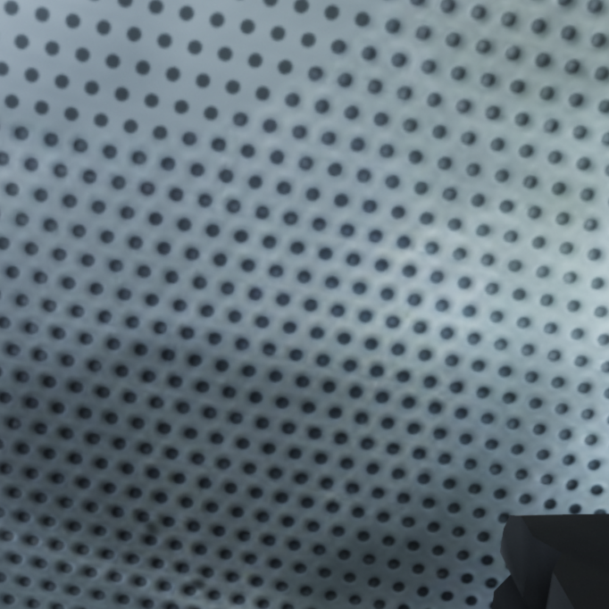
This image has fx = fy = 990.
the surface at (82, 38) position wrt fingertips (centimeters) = left 1.0 / up 3.8 / forward 8.4
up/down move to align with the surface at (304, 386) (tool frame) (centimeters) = down 2.5
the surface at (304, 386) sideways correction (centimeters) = right 2.9
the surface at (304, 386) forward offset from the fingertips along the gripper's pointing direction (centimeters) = 8.2
